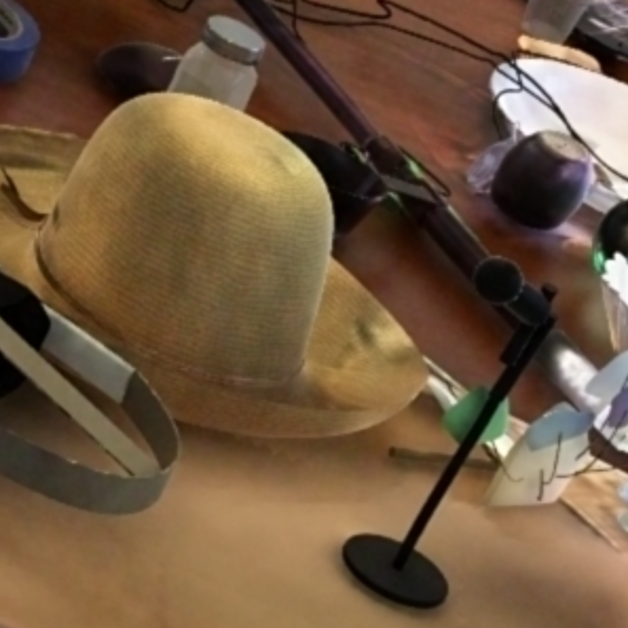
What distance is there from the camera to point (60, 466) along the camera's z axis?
2866mm

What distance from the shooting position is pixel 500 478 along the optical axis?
3.21 m

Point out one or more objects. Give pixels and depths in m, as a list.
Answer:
- dark purple container (536, 193): 3.622 m
- artificial flowers (519, 476): 3.222 m
- blue masking tape (15, 51): 3.448 m
- small black stand (409, 578): 3.075 m

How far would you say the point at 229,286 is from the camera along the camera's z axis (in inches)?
123.45

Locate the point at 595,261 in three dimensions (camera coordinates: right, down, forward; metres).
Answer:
(0.197, -0.037, 3.614)

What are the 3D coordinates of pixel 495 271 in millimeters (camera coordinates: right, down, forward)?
(104, -24, 2961)

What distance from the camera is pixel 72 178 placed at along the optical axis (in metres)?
3.17

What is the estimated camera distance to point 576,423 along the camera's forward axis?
3.17 meters

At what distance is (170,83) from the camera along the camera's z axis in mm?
3515

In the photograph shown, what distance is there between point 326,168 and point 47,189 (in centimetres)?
26.9

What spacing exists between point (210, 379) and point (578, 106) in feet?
2.54

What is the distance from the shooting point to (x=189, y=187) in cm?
311.7

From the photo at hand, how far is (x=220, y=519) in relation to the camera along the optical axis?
305.3cm

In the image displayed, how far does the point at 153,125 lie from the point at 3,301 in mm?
213

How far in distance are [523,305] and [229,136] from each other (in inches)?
10.58
